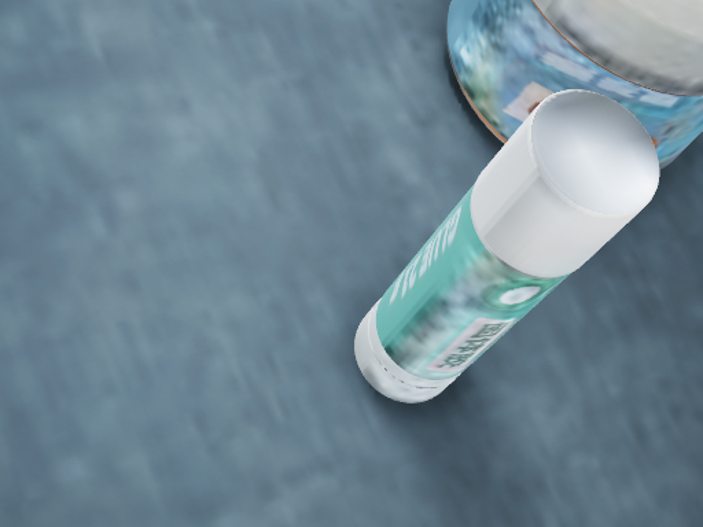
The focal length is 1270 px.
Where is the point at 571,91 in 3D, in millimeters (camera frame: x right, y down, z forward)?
(37, -29, 214)

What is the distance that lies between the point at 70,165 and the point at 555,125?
0.402 ft

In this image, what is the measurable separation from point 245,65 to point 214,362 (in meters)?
0.080

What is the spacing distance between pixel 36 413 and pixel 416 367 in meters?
0.079

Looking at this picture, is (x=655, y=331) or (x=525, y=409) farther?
(x=655, y=331)

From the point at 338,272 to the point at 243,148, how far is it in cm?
3.8

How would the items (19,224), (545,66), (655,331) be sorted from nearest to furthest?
(19,224) < (545,66) < (655,331)

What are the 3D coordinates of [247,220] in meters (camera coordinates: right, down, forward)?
(-0.024, -0.010, 0.293)

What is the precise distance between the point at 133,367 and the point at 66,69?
0.246 feet

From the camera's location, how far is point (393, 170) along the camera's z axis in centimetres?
31.3

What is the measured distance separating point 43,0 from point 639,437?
176 millimetres

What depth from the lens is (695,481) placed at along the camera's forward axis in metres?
0.303

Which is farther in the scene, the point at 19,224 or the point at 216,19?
the point at 216,19

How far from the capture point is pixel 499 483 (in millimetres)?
285

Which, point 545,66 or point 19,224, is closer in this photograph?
point 19,224

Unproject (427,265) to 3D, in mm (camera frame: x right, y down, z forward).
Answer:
(15, 0, 247)

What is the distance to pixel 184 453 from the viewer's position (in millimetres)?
264

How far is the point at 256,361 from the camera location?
0.914 ft

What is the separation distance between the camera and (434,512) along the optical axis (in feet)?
0.909

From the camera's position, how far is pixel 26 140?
28.3cm

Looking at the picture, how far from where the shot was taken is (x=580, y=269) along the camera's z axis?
0.319m

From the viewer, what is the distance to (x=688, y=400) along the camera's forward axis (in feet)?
1.026

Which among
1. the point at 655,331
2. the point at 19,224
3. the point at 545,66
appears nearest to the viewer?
the point at 19,224
